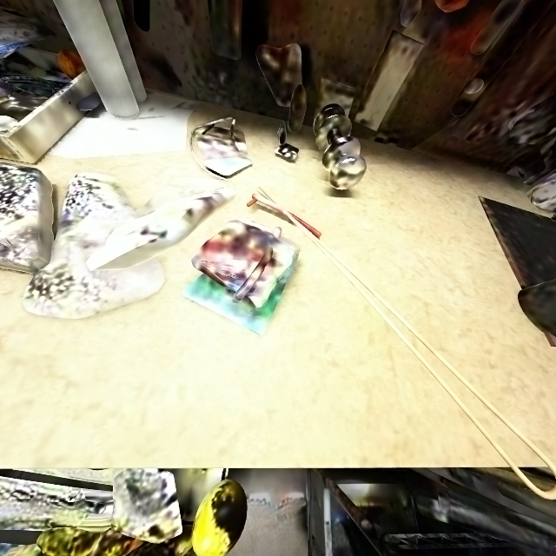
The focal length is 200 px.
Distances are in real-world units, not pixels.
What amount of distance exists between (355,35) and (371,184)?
0.816ft

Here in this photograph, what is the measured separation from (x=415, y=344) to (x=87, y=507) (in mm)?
423

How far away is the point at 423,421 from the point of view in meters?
0.20

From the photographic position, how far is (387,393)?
0.21m

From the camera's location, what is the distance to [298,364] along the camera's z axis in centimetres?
20.9

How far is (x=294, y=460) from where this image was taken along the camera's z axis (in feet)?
0.56

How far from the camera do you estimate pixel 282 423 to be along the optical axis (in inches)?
7.16

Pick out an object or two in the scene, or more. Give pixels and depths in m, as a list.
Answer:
- shiny metal knob [340, 169]: 0.301 m
- clear plastic packaging [208, 135]: 0.355 m
- plastic bag [189, 209]: 0.200 m

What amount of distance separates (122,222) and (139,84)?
1.038 feet

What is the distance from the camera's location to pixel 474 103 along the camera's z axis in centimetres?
39.6

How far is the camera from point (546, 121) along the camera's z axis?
40.1 centimetres

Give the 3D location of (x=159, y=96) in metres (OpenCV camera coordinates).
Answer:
(-0.240, -0.367, 0.398)

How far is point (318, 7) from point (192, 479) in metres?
0.78

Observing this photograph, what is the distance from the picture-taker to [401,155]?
464 millimetres

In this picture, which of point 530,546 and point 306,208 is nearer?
point 306,208

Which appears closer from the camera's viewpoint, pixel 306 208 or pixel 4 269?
pixel 4 269

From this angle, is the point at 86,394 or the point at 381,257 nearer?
the point at 86,394

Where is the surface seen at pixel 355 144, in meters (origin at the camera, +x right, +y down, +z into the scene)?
(0.123, -0.211, 0.311)
